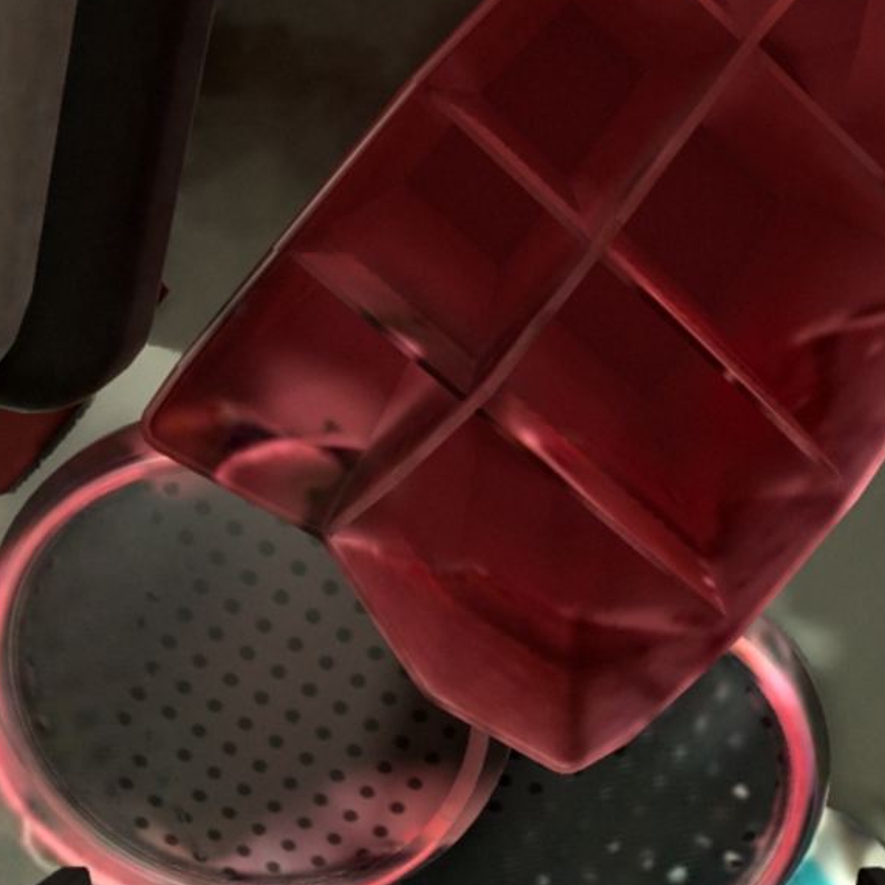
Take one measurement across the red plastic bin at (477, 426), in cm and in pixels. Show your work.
Actual size ≈ 14.3 cm
Edge pixels: (412, 74), (878, 468)
Size in pixels = √((878 − 412)² + (468 − 74)²) = 610 px
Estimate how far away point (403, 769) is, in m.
0.391
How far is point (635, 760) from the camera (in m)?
0.412
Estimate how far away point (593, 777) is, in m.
0.414
